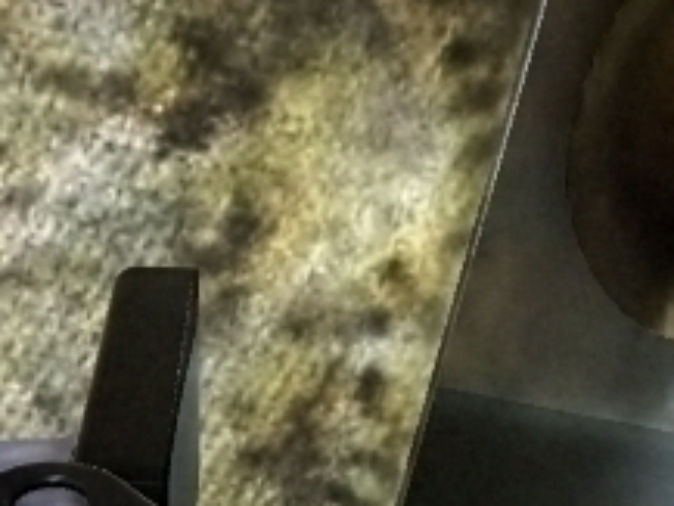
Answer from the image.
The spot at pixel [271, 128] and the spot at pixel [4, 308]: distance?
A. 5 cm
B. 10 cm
A
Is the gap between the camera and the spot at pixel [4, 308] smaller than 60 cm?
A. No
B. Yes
B
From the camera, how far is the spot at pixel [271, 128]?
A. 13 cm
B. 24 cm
B
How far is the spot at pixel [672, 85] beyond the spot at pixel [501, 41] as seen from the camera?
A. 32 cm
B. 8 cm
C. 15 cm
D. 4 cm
C
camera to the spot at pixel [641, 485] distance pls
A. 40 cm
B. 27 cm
A
